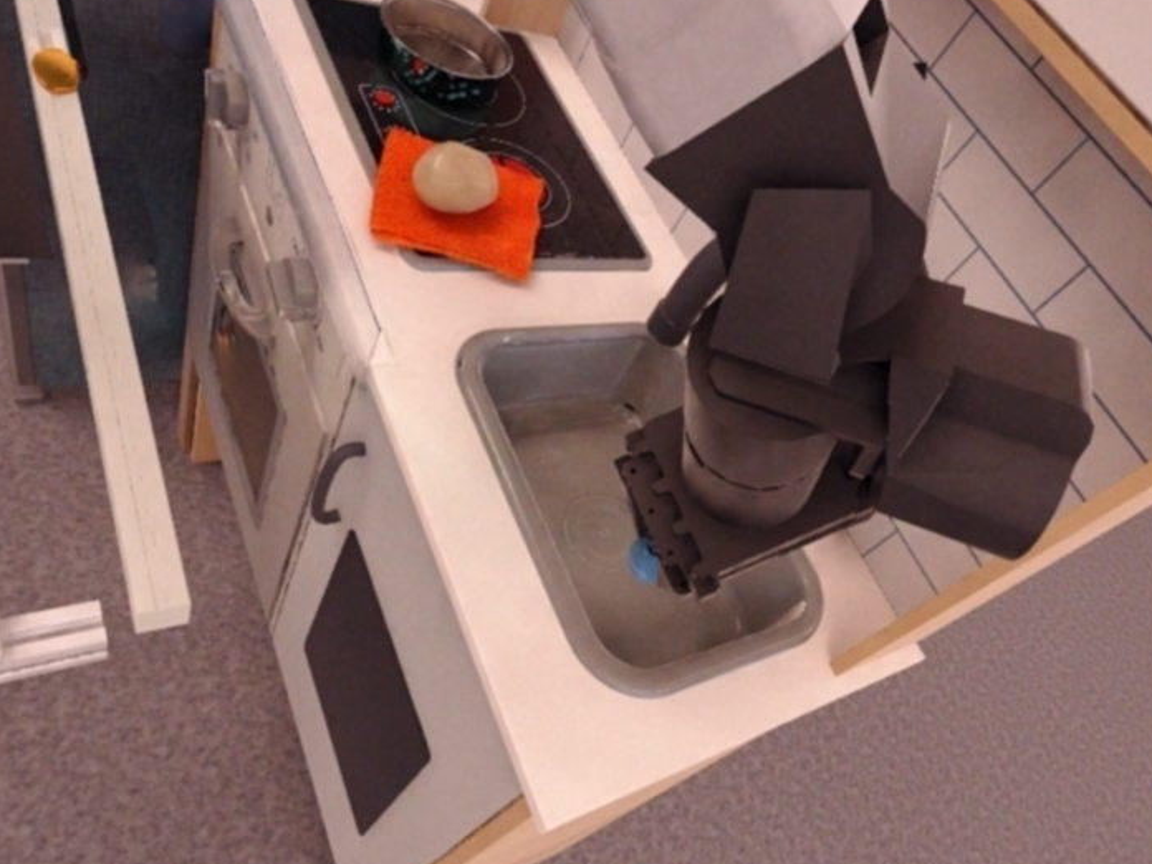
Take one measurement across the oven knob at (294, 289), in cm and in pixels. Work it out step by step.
Real span ≈ 4.2 cm
Opposite edges: (286, 256), (303, 320)
Span in the image = √((303 − 286)² + (320 − 256)²) = 66 px
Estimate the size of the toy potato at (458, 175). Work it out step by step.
Real span ≈ 5.3 cm
Opposite edges: (415, 187), (494, 167)
Span in the image = √((494 − 415)² + (187 − 167)²) = 81 px
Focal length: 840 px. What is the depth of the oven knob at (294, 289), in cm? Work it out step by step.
Depth = focal length × real span ÷ span in the image = 840 × 4.2 ÷ 66 = 53.5 cm
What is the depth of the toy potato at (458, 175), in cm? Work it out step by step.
Depth = focal length × real span ÷ span in the image = 840 × 5.3 ÷ 81 = 55.0 cm
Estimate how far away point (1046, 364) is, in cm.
24.5
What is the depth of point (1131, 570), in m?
1.93
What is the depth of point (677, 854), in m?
1.07
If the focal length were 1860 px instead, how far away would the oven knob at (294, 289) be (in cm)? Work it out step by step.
Depth = focal length × real span ÷ span in the image = 1860 × 4.2 ÷ 66 = 118.4 cm
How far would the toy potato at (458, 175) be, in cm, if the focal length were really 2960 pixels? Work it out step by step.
Depth = focal length × real span ÷ span in the image = 2960 × 5.3 ÷ 81 = 193.7 cm
